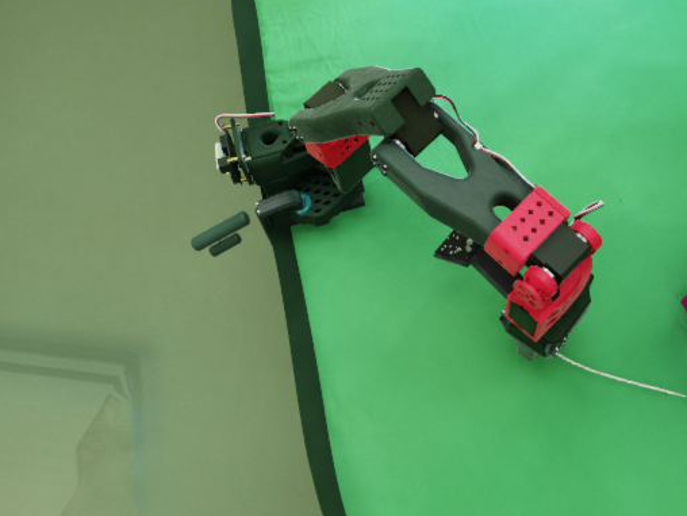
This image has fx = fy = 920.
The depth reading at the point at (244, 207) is 5.8 feet.
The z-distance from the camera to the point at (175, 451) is 5.1 feet.
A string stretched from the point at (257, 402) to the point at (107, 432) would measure 0.9 feet.
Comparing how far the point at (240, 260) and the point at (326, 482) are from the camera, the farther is the point at (240, 260).
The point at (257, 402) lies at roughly 5.2 feet from the camera.
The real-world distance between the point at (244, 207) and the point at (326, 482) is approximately 3.6 feet.
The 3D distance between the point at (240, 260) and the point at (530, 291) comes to 3.8 feet.
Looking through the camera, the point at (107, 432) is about 5.2 feet away.
